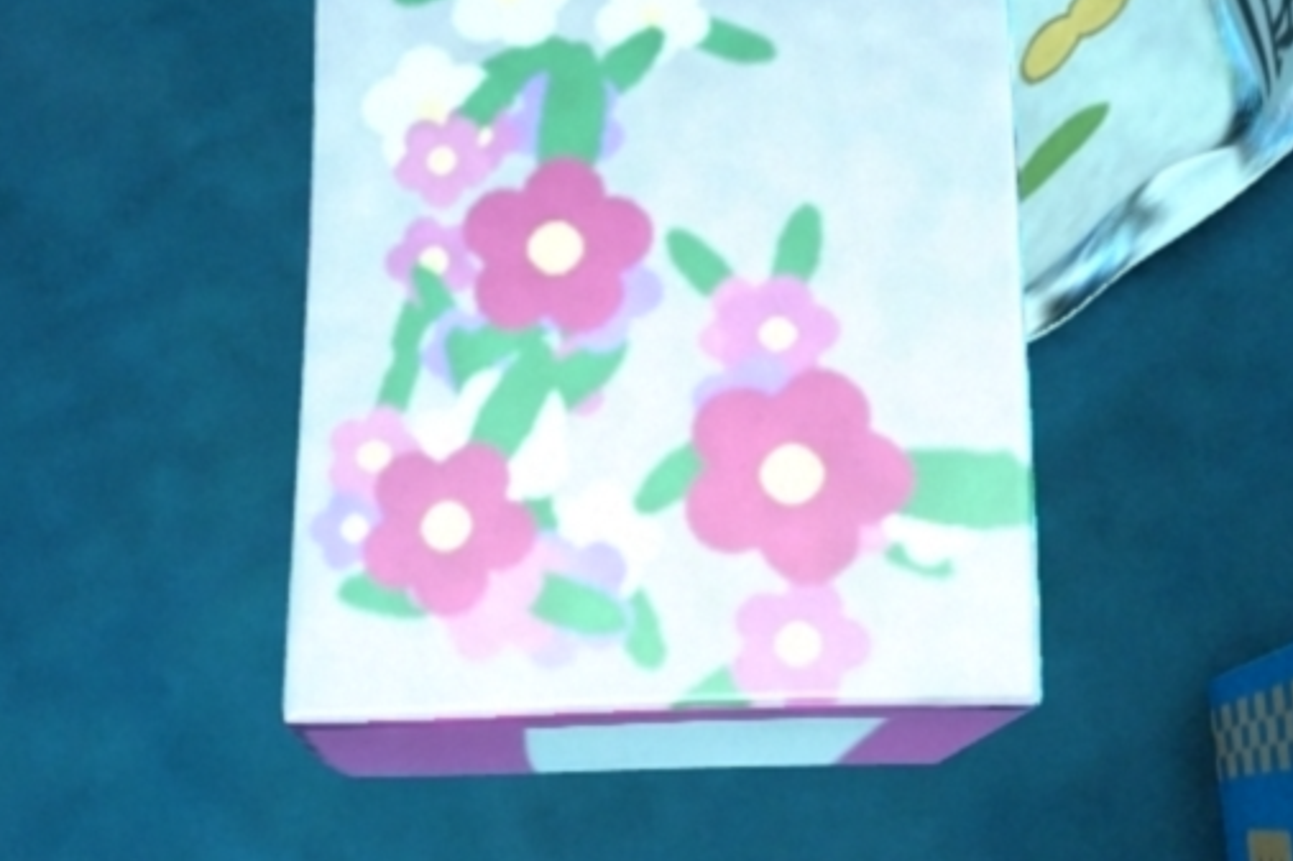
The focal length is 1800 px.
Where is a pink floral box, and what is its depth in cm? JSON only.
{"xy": [762, 458], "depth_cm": 14.0}
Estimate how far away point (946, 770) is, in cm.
28.9
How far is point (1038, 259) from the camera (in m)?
0.27
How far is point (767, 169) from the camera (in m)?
0.14
